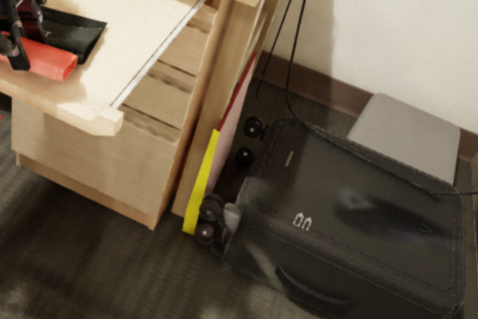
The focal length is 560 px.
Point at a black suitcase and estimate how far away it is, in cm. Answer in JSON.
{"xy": [344, 217], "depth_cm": 123.8}
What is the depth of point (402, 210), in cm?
129.1
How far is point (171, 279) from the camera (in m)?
1.27
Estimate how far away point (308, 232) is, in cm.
118.4
